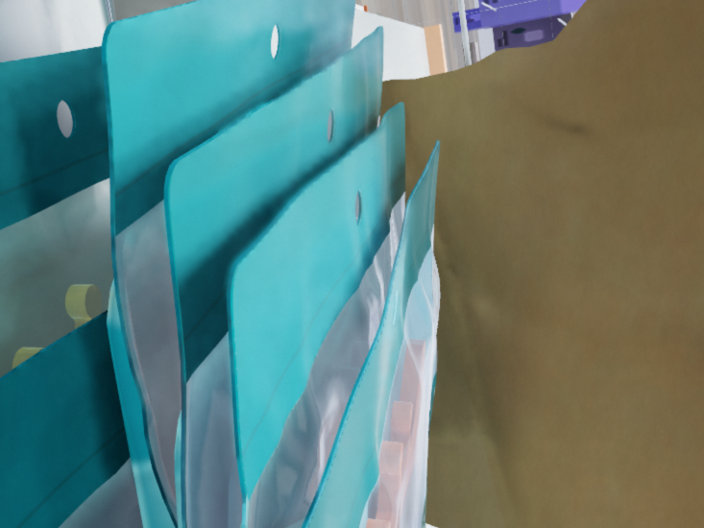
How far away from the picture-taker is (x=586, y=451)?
32.8 cm

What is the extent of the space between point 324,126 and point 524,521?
219 mm

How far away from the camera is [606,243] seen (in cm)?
31.0

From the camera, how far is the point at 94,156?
0.192 metres

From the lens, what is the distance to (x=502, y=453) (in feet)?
1.120

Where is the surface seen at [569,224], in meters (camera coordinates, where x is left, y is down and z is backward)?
(-0.078, -0.014, -0.314)

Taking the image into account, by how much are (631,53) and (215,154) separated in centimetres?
21.7

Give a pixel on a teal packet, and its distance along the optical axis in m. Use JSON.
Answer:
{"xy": [376, 444], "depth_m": 0.156}

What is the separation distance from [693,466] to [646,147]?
11.5cm

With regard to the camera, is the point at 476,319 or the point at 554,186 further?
the point at 476,319

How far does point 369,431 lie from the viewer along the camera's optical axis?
148 mm

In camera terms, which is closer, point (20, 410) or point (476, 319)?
point (20, 410)

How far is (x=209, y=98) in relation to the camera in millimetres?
155

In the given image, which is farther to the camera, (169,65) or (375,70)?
(375,70)

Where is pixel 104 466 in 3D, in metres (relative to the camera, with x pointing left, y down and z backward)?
(0.044, 0.036, -0.154)

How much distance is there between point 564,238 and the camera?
31.6 centimetres

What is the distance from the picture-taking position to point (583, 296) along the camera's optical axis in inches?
12.48

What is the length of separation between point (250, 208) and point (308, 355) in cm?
2.5
